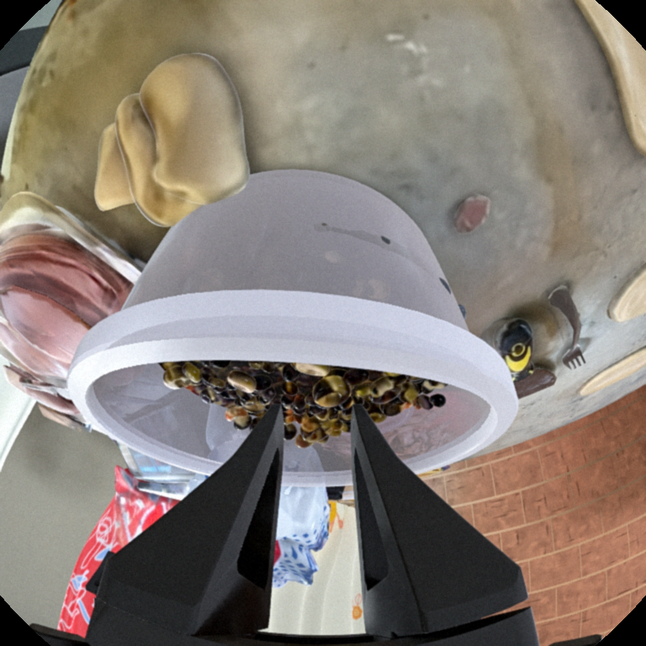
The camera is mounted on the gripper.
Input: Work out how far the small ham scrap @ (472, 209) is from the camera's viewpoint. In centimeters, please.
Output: 12.9
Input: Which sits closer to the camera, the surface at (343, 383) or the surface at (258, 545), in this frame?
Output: surface at (258, 545)
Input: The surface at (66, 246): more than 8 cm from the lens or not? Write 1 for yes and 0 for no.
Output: 1
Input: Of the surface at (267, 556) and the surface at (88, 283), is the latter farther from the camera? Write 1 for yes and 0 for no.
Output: 1
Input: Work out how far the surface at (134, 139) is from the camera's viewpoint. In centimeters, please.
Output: 7.8
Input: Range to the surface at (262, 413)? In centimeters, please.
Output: 20.3
